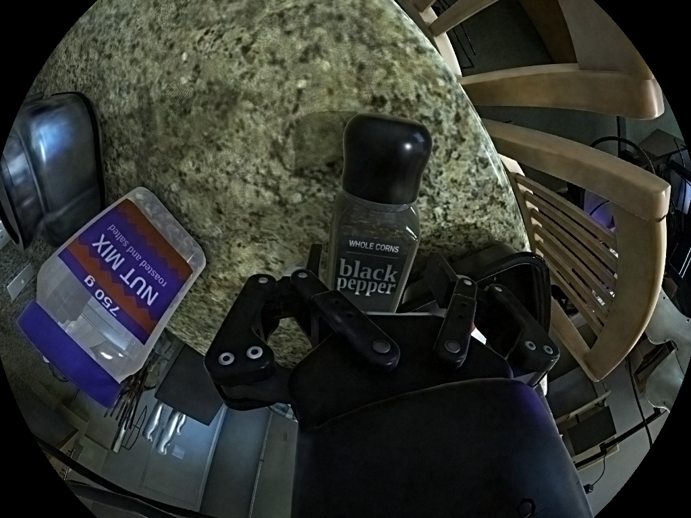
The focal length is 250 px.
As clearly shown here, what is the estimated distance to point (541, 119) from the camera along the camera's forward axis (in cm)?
80.1

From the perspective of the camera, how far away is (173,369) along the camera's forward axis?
1.207 feet

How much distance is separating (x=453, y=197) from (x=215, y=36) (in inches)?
8.26

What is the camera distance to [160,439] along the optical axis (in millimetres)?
320

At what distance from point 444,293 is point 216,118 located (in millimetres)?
194

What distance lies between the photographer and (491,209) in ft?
0.555

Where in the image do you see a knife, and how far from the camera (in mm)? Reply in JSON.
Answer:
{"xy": [160, 446], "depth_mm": 312}

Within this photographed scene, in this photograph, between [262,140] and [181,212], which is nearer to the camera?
[262,140]

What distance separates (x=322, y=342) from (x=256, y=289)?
0.039 m

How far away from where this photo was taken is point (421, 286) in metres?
0.201

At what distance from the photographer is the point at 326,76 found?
0.409 ft

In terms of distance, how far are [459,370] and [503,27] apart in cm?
133.7

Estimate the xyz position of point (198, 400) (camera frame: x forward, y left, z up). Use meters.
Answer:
(0.387, 0.303, -0.292)

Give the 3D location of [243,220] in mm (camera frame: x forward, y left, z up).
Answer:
(194, 85, 32)

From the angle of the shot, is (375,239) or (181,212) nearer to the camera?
(375,239)

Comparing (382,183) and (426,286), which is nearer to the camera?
(382,183)

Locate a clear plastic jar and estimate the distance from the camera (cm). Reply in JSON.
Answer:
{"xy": [112, 260], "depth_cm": 12.3}

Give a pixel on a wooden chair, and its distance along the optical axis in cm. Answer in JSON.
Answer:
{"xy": [604, 357], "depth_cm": 24.2}

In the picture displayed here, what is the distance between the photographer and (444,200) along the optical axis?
0.558ft

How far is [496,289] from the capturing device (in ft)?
0.381
